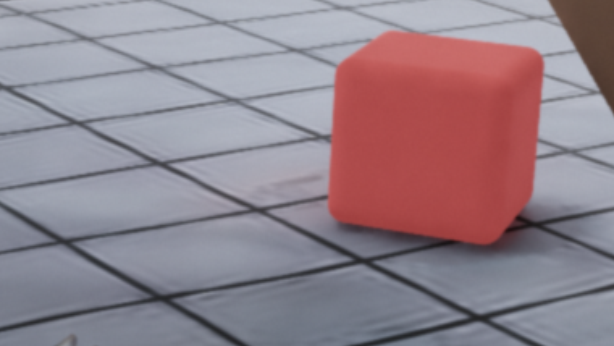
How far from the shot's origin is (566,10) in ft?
0.52

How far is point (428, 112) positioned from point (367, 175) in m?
0.02

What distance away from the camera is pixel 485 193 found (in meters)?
0.42

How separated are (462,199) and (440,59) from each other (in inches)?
1.21

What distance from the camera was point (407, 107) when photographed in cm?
41.8

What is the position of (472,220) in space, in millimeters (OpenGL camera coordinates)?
(35, -10, -421)

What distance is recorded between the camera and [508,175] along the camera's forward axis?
42.1 cm

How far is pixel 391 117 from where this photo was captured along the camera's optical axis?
0.42m

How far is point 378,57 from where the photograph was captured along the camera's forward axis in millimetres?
425

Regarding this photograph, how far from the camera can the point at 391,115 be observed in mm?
420

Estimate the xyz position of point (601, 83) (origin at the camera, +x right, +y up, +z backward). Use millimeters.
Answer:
(22, 7, -154)

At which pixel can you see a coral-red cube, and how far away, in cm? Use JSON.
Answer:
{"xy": [441, 136], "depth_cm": 41.8}

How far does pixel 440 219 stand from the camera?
1.387ft
